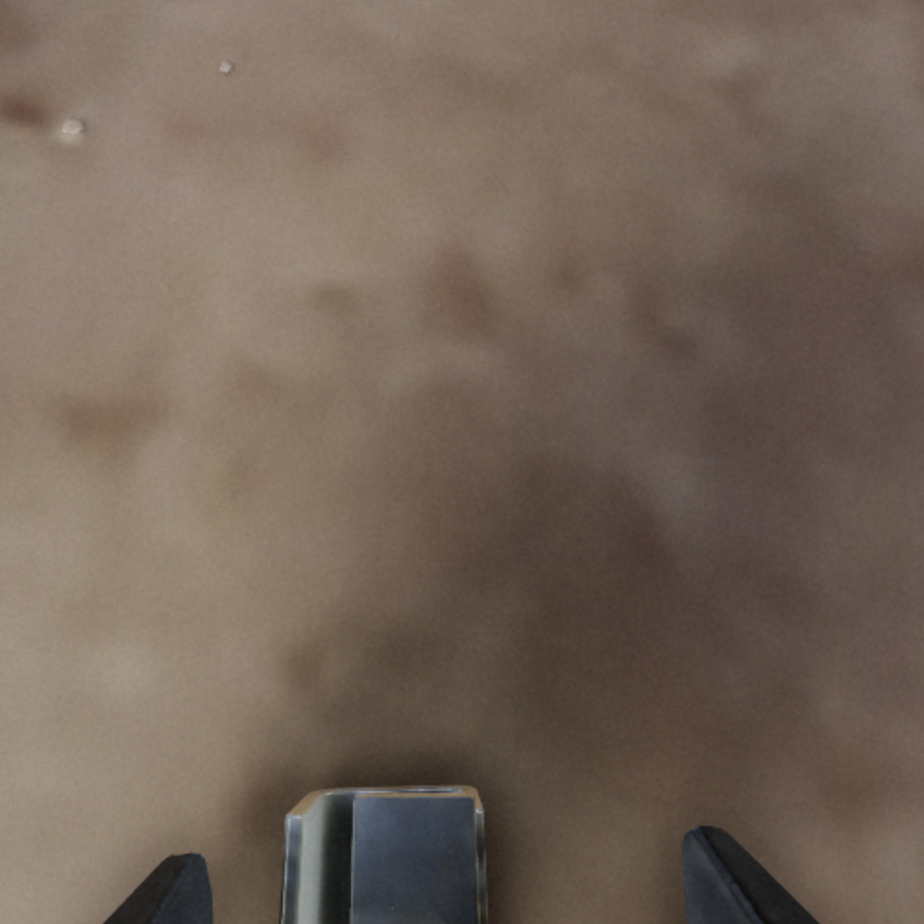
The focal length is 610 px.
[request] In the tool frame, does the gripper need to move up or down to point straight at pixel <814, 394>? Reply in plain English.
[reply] It's up.
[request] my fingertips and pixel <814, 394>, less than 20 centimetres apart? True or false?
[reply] True
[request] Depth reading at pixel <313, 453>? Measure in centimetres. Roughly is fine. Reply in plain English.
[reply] Approximately 12 centimetres.
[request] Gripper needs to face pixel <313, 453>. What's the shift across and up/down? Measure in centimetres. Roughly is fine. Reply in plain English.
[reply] Adjust 2 centimetres left and 4 centimetres up.
